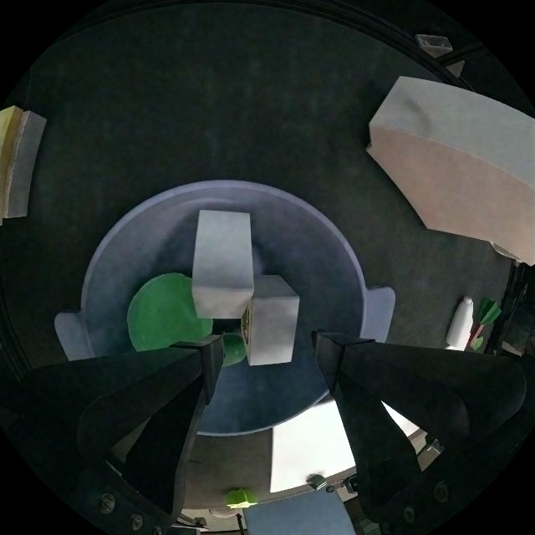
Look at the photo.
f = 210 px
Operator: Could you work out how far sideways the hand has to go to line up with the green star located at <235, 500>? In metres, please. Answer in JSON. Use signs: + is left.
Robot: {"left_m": 0.049}
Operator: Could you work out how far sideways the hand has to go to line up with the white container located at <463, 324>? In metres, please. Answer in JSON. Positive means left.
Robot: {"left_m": -0.250}
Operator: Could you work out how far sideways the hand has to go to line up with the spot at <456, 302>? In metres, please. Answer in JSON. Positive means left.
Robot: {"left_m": -0.247}
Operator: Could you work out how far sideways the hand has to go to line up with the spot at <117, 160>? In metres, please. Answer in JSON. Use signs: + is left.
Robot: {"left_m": 0.086}
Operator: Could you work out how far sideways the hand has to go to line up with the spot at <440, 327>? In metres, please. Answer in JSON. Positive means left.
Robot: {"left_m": -0.221}
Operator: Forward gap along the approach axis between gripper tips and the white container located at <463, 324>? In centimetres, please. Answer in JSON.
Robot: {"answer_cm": 8.0}
